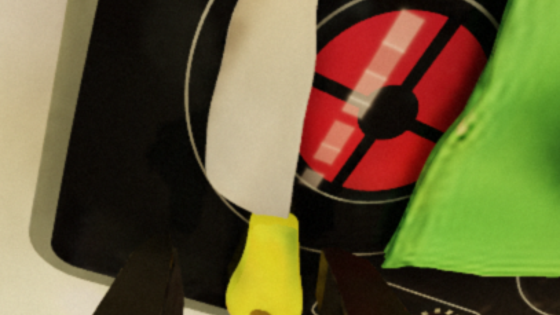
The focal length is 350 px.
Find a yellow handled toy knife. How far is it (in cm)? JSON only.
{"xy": [281, 11], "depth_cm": 7.8}
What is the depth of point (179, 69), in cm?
8.9
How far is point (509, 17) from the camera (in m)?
0.075
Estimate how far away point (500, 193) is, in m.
0.099
